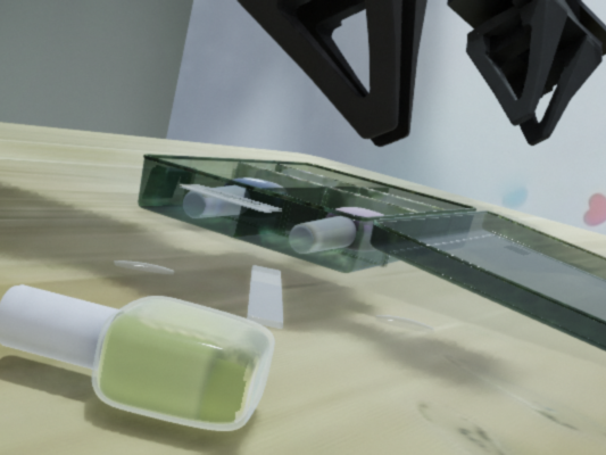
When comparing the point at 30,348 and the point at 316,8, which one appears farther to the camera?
the point at 316,8

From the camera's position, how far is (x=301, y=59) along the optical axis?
0.348 meters

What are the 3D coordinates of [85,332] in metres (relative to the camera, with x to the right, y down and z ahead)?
(-0.051, 0.025, 0.213)

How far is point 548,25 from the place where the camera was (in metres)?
0.552

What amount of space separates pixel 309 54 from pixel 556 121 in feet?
0.856

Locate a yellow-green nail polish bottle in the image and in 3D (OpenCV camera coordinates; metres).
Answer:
(150, 375), at (-0.034, 0.033, 0.200)

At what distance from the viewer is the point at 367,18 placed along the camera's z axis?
0.334 meters

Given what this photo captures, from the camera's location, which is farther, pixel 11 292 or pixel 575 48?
pixel 575 48

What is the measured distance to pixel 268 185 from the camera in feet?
1.673

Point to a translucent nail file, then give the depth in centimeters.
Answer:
(263, 281), 36.1 centimeters

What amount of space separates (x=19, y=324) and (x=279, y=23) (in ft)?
0.577

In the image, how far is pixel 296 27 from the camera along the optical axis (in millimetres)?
345

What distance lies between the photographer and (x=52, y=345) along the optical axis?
0.701 ft

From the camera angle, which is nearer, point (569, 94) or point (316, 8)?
point (316, 8)

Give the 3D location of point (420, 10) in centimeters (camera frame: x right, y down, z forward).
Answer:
(4.7, -8.7, 36.5)

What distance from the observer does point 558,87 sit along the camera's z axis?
0.570 meters

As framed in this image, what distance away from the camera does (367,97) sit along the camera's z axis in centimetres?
34.2

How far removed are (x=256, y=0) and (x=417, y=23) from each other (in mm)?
67
